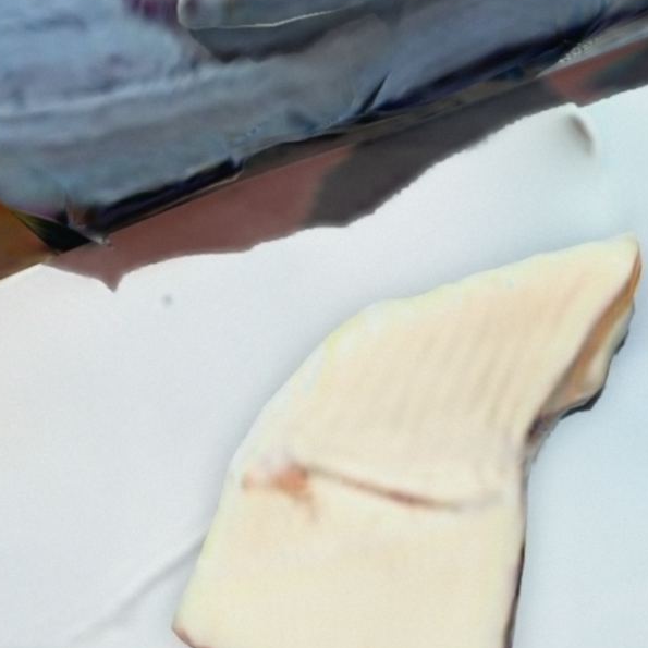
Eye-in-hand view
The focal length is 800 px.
(1) How far back from the lens is the surface at (300, 606) (inches)?
Solution: Around 5.5 inches.
(2) Checking: how far is the cream small cloth at (401, 581) from the surface at (377, 17) (inches)?
Solution: Around 4.0 inches.
(3) The surface at (185, 170) further away than the cream small cloth at (401, 581)?
Solution: Yes.
(4) Estimate the camera's range to the surface at (377, 17). In inches, please.
Solution: Around 5.8 inches.
(5) please estimate depth for the surface at (315, 110)
In inches, please.
Solution: Around 6.0 inches.
(6) How far into the scene is the surface at (405, 87), counting from the camera (inches)?
Solution: Around 6.6 inches.
(7) What depth would a depth sensor at the camera report for the surface at (135, 141) (inches)?
Solution: Around 6.0 inches.
